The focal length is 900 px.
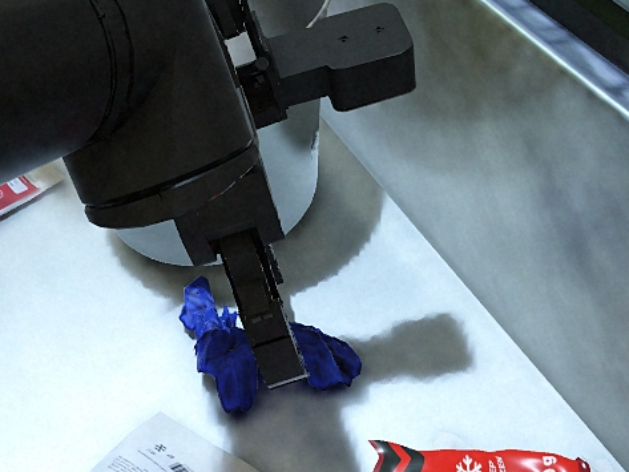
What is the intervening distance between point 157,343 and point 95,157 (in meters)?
0.34

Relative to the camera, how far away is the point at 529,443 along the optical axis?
592mm

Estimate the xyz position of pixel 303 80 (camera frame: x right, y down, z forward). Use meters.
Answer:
(-0.006, -0.081, 0.474)

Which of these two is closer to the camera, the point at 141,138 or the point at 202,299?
the point at 141,138

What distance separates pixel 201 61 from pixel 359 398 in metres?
0.34

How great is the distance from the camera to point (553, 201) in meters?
0.54

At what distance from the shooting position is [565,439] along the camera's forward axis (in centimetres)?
59.2

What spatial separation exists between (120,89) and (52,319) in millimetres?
408

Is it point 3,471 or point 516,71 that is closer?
point 516,71

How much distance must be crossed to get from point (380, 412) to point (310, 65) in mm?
258

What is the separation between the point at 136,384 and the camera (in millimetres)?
639

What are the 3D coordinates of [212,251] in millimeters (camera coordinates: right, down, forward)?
(-57, 9, 500)

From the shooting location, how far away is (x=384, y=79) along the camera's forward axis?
0.48 m

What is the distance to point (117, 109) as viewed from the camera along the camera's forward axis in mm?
320

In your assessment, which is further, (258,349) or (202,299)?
(202,299)

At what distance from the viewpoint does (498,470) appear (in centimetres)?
53.1

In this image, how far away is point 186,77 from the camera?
0.34 m

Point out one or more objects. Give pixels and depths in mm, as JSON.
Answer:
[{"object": "blue cloth", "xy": [232, 362], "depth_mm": 613}]
